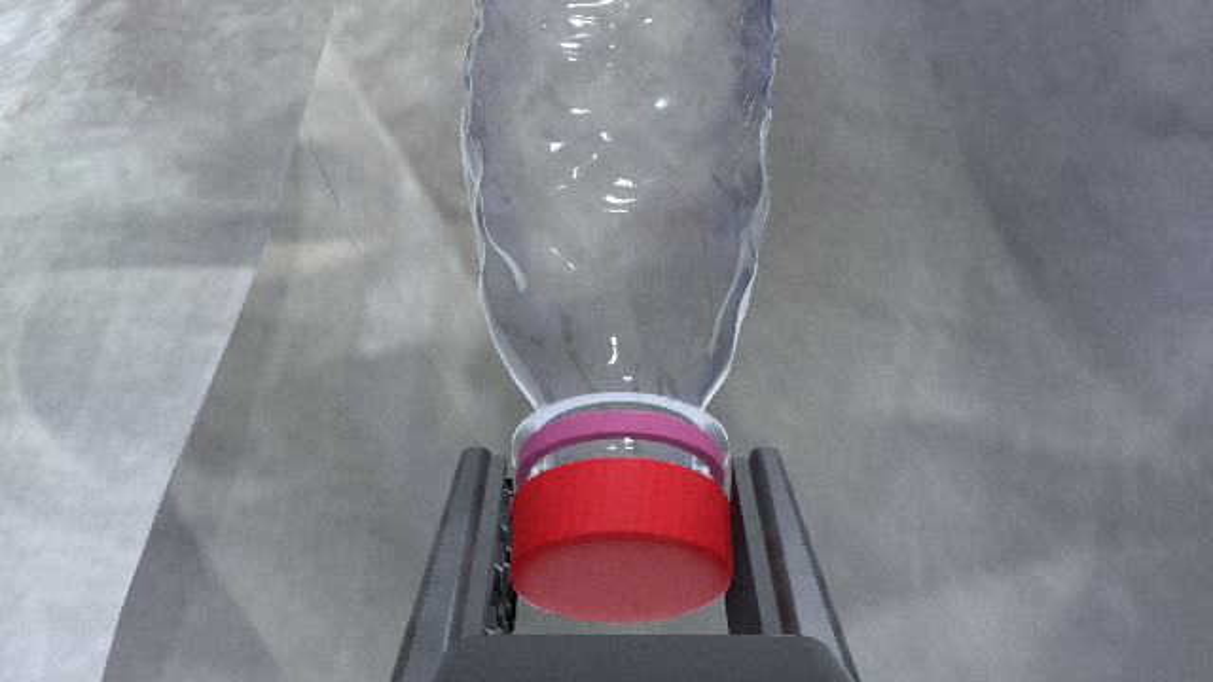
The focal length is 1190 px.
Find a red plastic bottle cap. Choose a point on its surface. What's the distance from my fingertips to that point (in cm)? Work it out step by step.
Where the fingertips would meet: at (619, 527), depth ≈ 16.6 cm
Red plastic bottle cap: at (668, 552), depth ≈ 15.1 cm
Ahead = object depth − fingertip depth = 15.1 − 16.6 = -1.5 cm
Right of the fingertips ≈ 0.6 cm
Down from the fingertips ≈ 0.1 cm
Total distance = √(ahead² + right² + down²) = √((-1.5)² + 0.6² + 0.1²) = 1.6 cm
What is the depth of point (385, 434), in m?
0.206
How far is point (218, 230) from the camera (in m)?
0.197
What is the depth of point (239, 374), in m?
0.210
